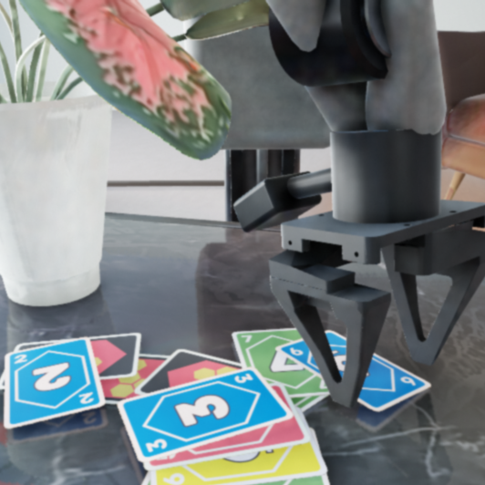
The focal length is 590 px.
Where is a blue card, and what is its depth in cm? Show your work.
Location: (67, 376)
Edge pixels: (4, 392), (97, 369)
Size in the image = √((97 − 4)² + (392 − 369)²) = 96 px
Real size ≈ 5.6 cm
Distance = focal length × real size ÷ size in the image = 590 × 5.6 ÷ 96 = 34.4 cm
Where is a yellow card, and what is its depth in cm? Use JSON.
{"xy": [220, 473], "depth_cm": 28.9}
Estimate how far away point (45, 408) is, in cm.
33.7
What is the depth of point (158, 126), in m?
0.28
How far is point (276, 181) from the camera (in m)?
0.36
